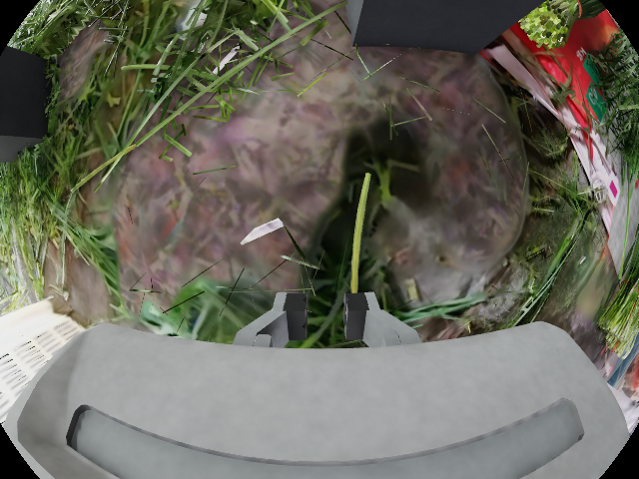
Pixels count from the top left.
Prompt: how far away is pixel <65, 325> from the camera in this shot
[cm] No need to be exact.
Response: around 24 centimeters

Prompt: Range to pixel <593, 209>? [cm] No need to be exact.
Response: around 22 centimeters

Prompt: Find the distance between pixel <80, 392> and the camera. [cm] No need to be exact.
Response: around 4 centimeters

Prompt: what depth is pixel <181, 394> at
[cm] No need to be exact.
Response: around 5 centimeters

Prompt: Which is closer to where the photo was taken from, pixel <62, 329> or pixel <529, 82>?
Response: pixel <529, 82>

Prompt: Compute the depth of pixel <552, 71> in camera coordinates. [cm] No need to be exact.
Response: around 18 centimeters

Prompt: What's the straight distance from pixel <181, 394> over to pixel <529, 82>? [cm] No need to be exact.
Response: around 39 centimeters

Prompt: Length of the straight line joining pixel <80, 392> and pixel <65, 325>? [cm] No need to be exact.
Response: around 39 centimeters

